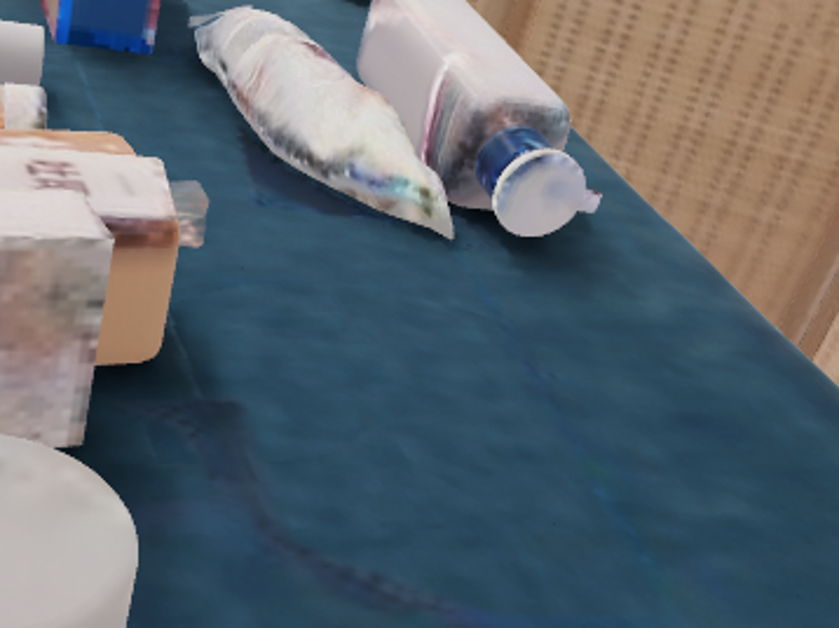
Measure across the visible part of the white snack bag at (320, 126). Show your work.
True size ≈ 4.8 cm
Opposite edges: (290, 165), (357, 82)
Apparent size = √((357 - 290)² + (165 - 82)²) = 107 px
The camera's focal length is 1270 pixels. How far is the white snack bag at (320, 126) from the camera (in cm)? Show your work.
Distance = focal length · true size / apparent size = 1270 · 4.8 / 107 = 57.0 cm
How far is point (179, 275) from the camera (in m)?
0.49
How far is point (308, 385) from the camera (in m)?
0.44
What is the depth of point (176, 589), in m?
0.35
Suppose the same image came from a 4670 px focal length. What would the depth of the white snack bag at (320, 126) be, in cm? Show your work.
Distance = focal length · true size / apparent size = 4670 · 4.8 / 107 = 209.5 cm
